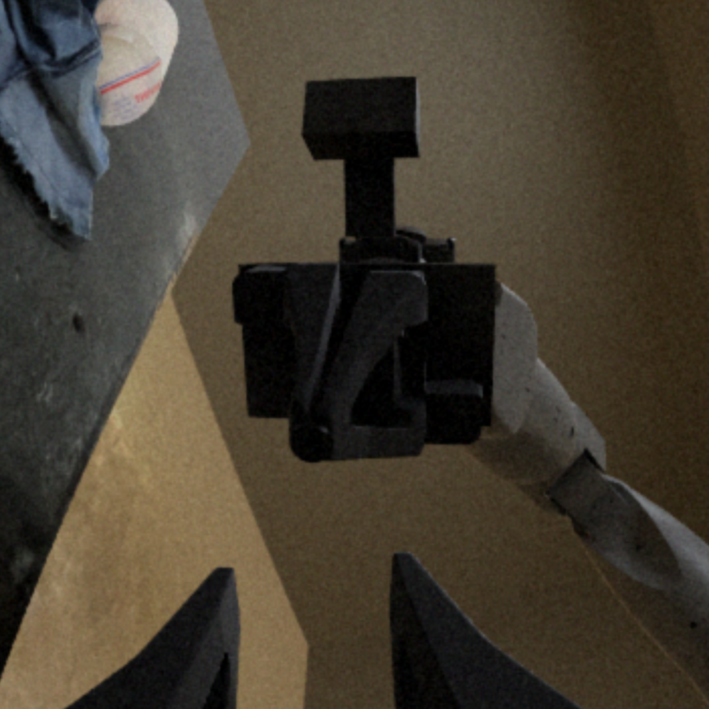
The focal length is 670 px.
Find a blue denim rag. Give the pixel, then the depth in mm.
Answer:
(19, 45), 366 mm

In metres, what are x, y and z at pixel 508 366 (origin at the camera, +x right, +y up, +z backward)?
(0.099, -0.008, -0.423)

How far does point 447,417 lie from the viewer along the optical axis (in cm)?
24.4

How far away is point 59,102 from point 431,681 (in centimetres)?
44.4

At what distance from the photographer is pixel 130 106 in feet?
1.561

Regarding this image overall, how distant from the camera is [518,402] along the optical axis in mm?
452

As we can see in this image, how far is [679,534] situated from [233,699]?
0.653m

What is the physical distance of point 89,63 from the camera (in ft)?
1.366

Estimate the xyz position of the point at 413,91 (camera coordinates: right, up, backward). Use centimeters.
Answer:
(2.2, 9.7, -23.3)

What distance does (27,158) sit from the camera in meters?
0.372

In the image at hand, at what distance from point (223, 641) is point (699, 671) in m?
0.644

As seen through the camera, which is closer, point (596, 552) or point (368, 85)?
point (368, 85)

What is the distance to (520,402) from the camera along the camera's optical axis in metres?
0.456

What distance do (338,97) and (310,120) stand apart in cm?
1.4

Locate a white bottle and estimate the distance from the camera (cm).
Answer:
[124, 19], 44.9 cm

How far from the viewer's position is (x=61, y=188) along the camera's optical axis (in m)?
0.407

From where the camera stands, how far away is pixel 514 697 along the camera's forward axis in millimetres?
60

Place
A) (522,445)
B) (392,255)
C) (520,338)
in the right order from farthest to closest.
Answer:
1. (522,445)
2. (520,338)
3. (392,255)

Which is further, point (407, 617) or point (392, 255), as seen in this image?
point (392, 255)
